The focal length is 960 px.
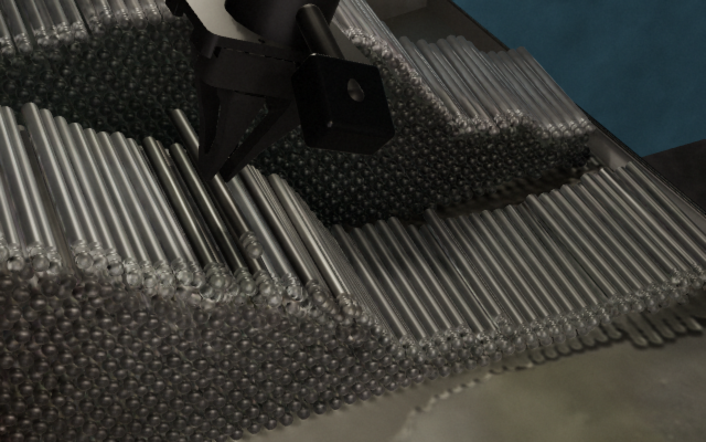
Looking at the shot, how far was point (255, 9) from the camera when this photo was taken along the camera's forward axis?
0.49m

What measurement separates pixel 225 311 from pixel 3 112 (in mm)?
180

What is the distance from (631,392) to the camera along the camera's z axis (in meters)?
0.66

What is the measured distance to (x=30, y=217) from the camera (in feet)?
1.64

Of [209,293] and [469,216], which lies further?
[469,216]

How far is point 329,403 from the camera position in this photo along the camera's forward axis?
64.5cm

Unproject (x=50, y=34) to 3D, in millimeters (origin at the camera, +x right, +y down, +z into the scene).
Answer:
(-196, -120, 619)

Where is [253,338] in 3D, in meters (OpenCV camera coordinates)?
(-0.061, 0.072, 0.583)

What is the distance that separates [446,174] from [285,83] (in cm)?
31.6

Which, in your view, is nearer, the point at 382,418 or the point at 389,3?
the point at 382,418

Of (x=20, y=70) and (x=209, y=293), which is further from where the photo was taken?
(x=20, y=70)

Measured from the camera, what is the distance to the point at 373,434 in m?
0.63

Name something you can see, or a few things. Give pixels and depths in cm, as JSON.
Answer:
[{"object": "steel rod", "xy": [241, 231], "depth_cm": 52.5}]

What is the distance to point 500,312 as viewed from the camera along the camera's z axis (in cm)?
68.5

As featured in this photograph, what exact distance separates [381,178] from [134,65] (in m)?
0.23

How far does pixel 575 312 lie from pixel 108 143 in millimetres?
350

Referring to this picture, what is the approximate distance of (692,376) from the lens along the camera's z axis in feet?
2.18

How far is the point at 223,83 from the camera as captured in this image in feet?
1.60
